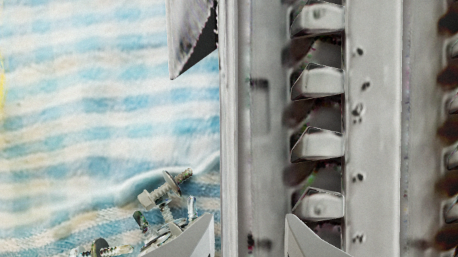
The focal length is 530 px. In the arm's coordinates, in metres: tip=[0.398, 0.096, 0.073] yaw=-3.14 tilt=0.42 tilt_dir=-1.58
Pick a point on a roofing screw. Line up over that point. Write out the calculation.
Roofing screw: at (76, 256)
Going straight down, the gripper lands at: (250, 214)
Error right in the picture: about -0.074 m
Error up in the picture: about -0.021 m
Picture right, in the arm's axes = (cos(yaw), sin(yaw)) = (cos(-3.14), sin(-3.14)) = (-1.000, -0.002)
Picture up, in the arm's axes = (-sin(yaw), cos(yaw)) = (0.002, -1.000)
Move = error right * picture right + error up * picture up = -0.074 * (-1.000, -0.002) + (-0.021) * (0.002, -1.000) = (0.074, 0.021) m
Goal = tip + move = (0.398, 0.096) + (0.074, 0.021) = (0.472, 0.117) m
Length of the move = sqrt(0.074^2 + 0.021^2) = 0.077 m
Lined up before moving (within 0.02 m)? 0.077 >= 0.02, so no
